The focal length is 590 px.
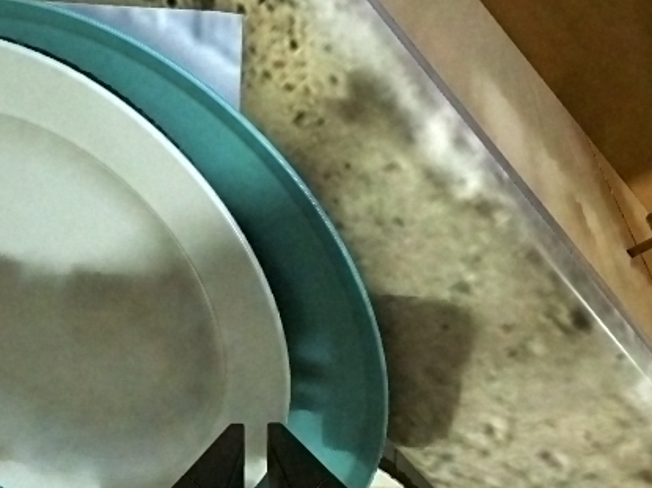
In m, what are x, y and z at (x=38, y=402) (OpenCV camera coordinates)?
(-0.139, 0.077, 0.267)

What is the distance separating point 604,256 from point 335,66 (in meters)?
0.311

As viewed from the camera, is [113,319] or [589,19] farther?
[589,19]

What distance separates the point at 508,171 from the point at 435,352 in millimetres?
66

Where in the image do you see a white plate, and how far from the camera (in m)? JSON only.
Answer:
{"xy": [118, 281], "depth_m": 0.220}

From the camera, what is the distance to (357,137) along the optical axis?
185 mm

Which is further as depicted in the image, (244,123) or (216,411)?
(216,411)

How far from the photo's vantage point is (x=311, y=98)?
18.2 centimetres

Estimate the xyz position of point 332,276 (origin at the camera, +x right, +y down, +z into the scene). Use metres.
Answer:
(0.001, 0.011, 0.193)

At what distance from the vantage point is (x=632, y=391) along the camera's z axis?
7.98 inches

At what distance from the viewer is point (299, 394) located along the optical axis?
22.7 cm

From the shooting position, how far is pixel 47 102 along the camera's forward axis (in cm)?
17.1

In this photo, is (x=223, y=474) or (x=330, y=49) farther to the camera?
(x=330, y=49)

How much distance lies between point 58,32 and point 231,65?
55mm

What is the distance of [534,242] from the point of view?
189mm

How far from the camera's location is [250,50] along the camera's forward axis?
18.0 cm

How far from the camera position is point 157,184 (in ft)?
0.574

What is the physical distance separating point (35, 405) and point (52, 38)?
0.585ft
